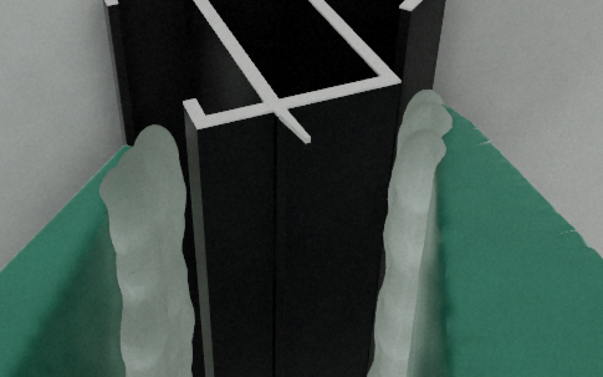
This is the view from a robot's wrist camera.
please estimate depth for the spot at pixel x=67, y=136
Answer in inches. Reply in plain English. The depth is 3.5 inches.
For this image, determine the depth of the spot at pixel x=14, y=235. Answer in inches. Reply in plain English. Somewhere near 3.7 inches.
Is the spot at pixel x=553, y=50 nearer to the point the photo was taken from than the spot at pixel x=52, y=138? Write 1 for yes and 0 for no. 0
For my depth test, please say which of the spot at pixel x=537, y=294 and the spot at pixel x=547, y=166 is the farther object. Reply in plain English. I'd go with the spot at pixel x=547, y=166.
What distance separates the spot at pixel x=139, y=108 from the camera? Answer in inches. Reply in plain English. It's about 3.4 inches away.
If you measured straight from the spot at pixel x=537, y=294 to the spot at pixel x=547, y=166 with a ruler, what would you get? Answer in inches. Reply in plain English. Just about 3.0 inches.
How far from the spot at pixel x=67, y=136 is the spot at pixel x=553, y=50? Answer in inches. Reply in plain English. 2.6 inches or so.
